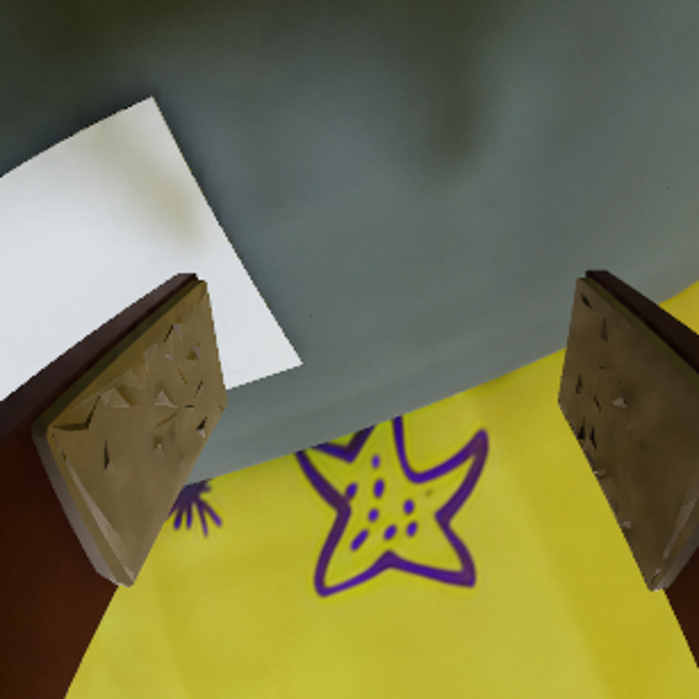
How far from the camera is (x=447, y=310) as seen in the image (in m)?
0.148

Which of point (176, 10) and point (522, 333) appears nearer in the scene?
point (176, 10)

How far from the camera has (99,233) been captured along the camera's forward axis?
0.082 metres

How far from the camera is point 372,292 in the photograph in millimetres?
128

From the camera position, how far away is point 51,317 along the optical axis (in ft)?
0.323

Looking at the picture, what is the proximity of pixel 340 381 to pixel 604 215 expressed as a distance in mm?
110

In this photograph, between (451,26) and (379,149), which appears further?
(379,149)

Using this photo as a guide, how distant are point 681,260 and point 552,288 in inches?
3.35

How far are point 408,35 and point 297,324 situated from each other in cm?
8.5

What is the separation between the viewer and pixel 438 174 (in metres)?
0.095

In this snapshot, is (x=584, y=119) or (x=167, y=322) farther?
(x=584, y=119)

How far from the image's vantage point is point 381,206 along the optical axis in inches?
3.94

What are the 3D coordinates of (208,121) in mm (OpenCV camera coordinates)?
(-26, -39, 71)

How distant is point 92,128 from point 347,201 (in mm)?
56

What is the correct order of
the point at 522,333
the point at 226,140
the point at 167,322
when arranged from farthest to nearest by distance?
the point at 522,333 → the point at 226,140 → the point at 167,322

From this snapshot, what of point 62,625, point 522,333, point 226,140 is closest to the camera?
point 62,625

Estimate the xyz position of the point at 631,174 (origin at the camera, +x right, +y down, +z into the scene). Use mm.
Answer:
(85, -51, 111)

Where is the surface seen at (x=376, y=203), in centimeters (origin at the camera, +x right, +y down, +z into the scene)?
(0.6, -3.3, 9.9)

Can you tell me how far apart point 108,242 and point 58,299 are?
0.024m

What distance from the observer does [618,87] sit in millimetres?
82

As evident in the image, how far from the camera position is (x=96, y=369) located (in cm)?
4.1

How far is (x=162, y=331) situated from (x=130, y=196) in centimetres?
4.0

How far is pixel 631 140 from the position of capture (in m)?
0.098
